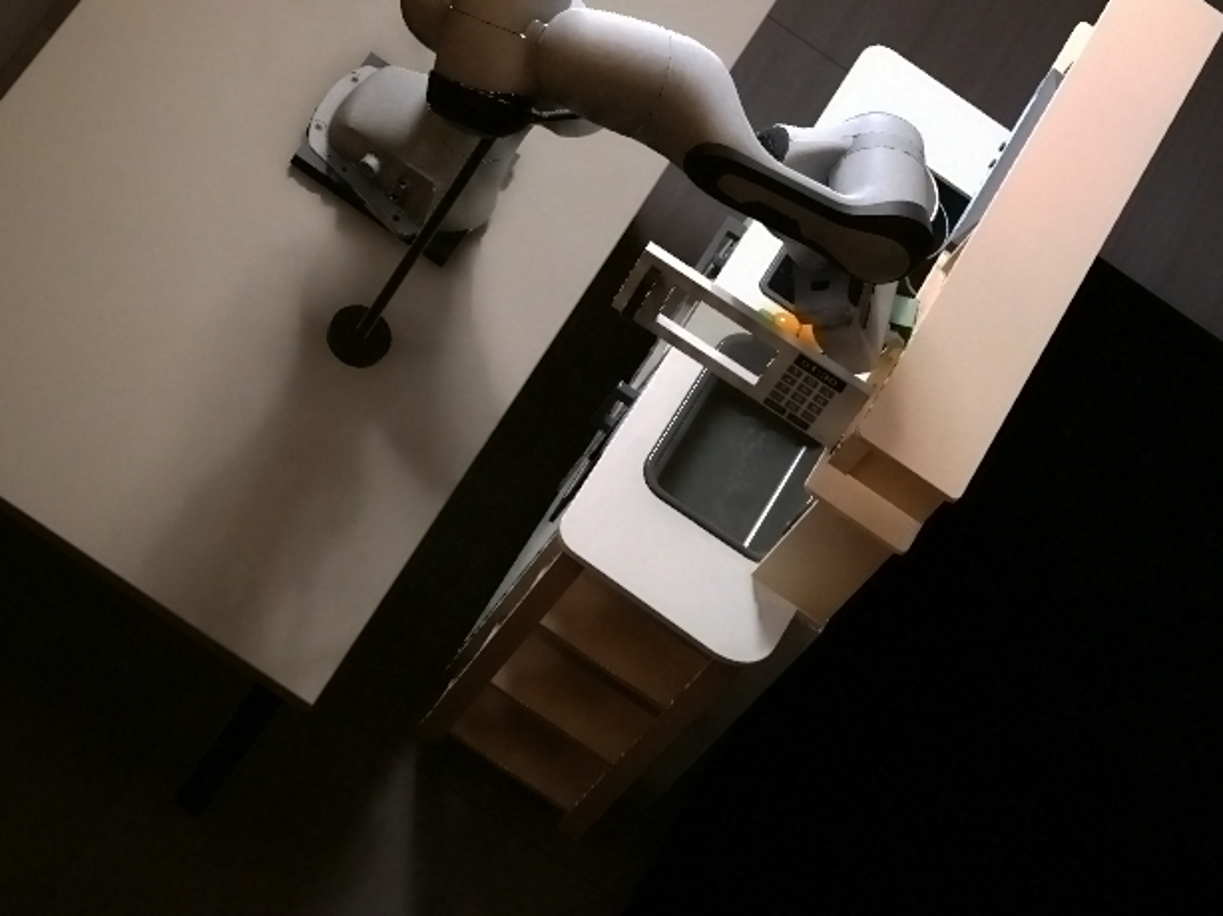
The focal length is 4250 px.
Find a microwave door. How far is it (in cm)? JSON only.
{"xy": [670, 313], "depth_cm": 427.9}
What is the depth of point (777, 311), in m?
4.680
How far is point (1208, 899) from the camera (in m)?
5.202
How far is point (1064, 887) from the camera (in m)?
5.133
